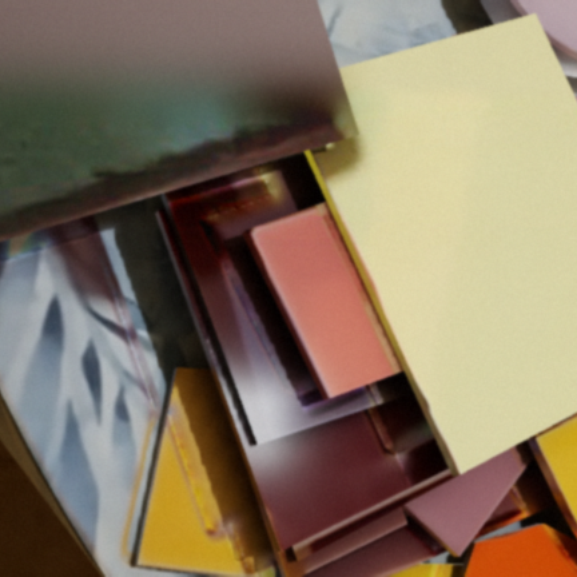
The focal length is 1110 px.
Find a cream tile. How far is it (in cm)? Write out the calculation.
Pixel: (545, 285)
Endpoints: (402, 50), (574, 414)
Span in the image = sqrt((574 - 402)^2 + (414 - 50)^2) = 403 px
True span: about 14.5 cm
Depth = focal length * true span / span in the image = 1110 * 14.5 / 403 = 39.9 cm
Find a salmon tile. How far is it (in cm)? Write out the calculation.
Pixel: (331, 282)
Endpoints: (283, 216), (361, 385)
Span in the image = sqrt((361 - 283)^2 + (385 - 216)^2) = 186 px
True span: about 6.3 cm
Depth = focal length * true span / span in the image = 1110 * 6.3 / 186 = 37.6 cm
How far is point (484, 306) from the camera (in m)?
0.395
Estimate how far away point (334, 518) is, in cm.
38.0
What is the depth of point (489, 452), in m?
0.383
